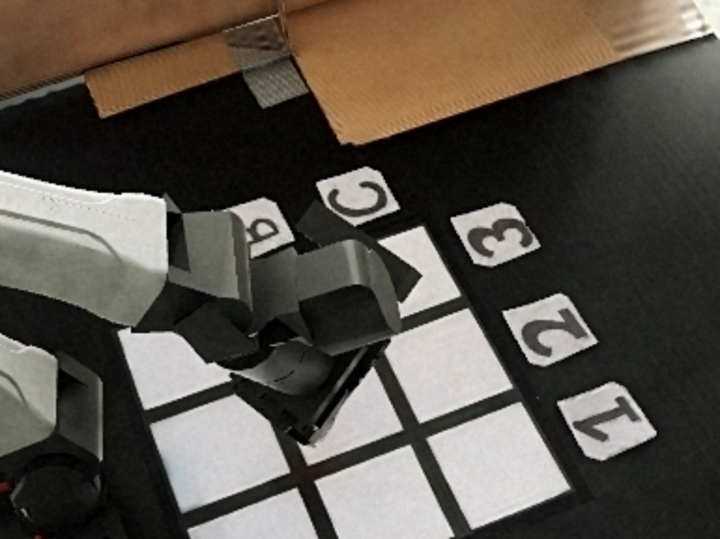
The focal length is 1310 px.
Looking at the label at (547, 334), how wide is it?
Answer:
approximately 5.9 centimetres
